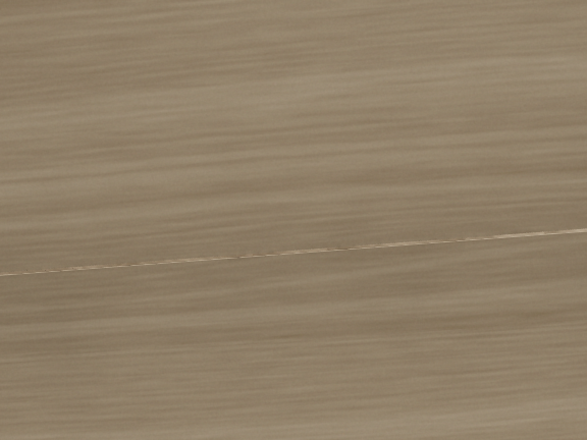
What distance is the point at (321, 22) from the camera at?
Estimated at 580 millimetres.
Please give distance of the point at (534, 257) from the point at (321, 22).
~133 millimetres
Depth reading at the point at (534, 257)?
The point at (534, 257) sits about 617 millimetres away.
what depth is the point at (95, 287) at
Roughly 620 millimetres.
need distance the point at (184, 45) to the point at (58, 253)
Around 104 millimetres.
Looking at this photo, what's the depth of the point at (184, 45)?
I'd estimate 583 millimetres.
The point at (58, 253) is how far from the camera?
The camera is 616 millimetres from the point at (58, 253).
Next, the distance between the point at (95, 287) and the point at (357, 97).
About 135 millimetres apart.
